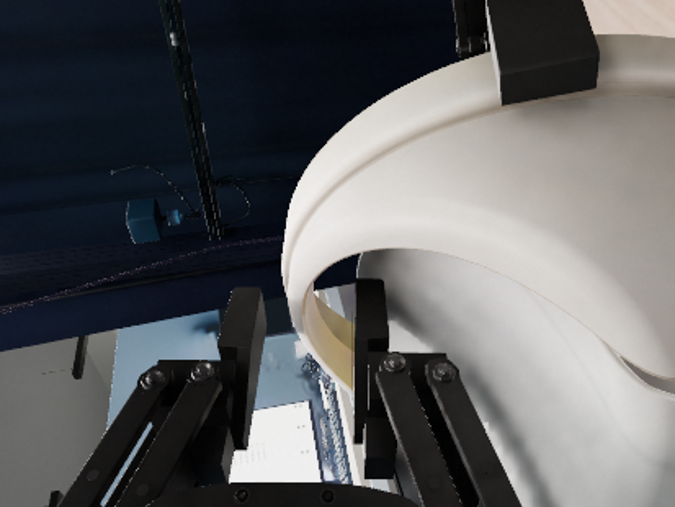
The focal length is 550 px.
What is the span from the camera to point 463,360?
0.125m

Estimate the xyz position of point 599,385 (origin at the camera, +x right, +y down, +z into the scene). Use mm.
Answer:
(42, 21, 86)

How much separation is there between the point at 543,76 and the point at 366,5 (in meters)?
1.486

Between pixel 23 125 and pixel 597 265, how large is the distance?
1.856 m

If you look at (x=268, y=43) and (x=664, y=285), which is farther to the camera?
(x=268, y=43)

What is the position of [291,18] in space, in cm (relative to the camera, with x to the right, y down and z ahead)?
(-12.0, -61.7, 144.8)

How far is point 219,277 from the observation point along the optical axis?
1.697 metres

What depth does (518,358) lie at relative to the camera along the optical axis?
0.105 metres

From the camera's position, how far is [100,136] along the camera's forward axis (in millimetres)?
1696

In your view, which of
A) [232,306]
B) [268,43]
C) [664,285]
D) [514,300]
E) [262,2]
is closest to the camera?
[664,285]

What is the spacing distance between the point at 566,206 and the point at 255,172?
6.051 ft

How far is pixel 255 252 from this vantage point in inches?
65.29

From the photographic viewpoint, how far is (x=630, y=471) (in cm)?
8.2

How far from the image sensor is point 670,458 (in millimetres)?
80

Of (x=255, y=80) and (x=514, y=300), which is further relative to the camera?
(x=255, y=80)

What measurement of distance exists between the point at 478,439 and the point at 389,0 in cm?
150.3

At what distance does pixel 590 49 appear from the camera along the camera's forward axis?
82mm

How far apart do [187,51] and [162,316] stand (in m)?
0.753

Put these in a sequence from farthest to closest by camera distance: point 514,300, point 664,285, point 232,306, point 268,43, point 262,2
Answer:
point 268,43 → point 262,2 → point 232,306 → point 514,300 → point 664,285

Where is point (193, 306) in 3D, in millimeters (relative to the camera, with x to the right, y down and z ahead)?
(-426, 158, 1638)

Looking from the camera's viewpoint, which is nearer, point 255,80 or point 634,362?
point 634,362

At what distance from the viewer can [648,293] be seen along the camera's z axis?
3.05 inches

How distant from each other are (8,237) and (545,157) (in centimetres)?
205.1
